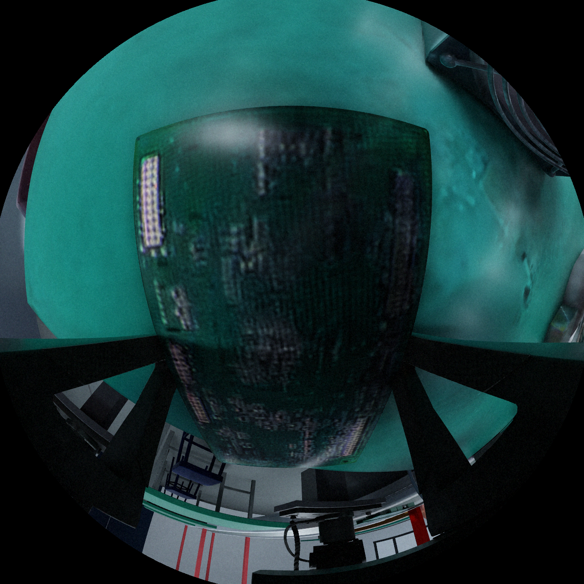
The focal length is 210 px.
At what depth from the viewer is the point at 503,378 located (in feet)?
0.075

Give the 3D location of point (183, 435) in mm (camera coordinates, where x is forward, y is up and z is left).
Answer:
(1108, -1045, 786)

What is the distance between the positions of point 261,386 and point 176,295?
4.1cm

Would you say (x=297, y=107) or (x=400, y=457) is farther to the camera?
(x=400, y=457)

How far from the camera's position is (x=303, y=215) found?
0.157 feet

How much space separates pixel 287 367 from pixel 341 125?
0.072 m

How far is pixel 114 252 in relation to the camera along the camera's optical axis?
0.222ft

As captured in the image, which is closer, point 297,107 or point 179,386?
point 297,107

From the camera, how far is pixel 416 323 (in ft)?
0.264

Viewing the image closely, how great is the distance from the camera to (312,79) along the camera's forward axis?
0.046 metres

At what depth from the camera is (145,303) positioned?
3.00 inches

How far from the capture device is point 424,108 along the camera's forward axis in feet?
0.157

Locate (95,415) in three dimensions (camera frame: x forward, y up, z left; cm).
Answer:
(16.7, -18.2, 29.0)

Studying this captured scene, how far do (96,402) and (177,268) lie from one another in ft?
1.137

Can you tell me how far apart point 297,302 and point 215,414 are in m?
0.063

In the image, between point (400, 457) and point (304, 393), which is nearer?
point (304, 393)

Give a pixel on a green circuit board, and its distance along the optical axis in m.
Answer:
(271,329), 0.059 m

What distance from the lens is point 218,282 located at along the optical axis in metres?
0.054
